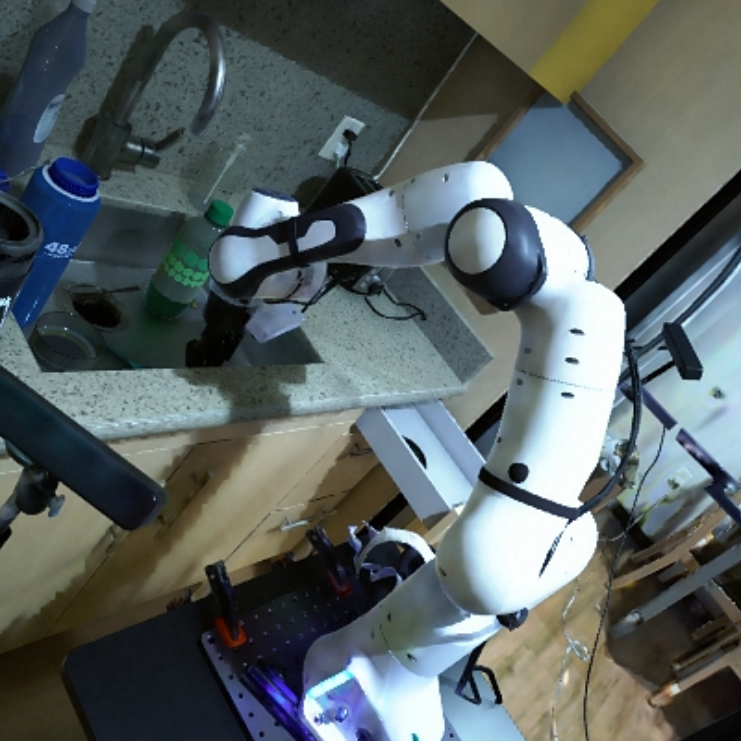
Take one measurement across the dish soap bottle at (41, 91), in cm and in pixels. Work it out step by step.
Real span ≈ 7.0 cm
Edges: (16, 79), (62, 101)
Apparent span = √((62 − 16)² + (101 − 79)²) = 51 px
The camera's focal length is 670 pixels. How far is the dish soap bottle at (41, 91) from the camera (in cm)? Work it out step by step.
Distance = focal length × real span / apparent span = 670 × 7.0 / 51 = 92.0 cm
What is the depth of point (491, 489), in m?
0.686
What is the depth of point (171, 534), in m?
1.302
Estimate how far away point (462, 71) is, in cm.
158.7
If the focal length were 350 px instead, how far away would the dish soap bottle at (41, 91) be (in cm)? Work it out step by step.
Distance = focal length × real span / apparent span = 350 × 7.0 / 51 = 48.0 cm
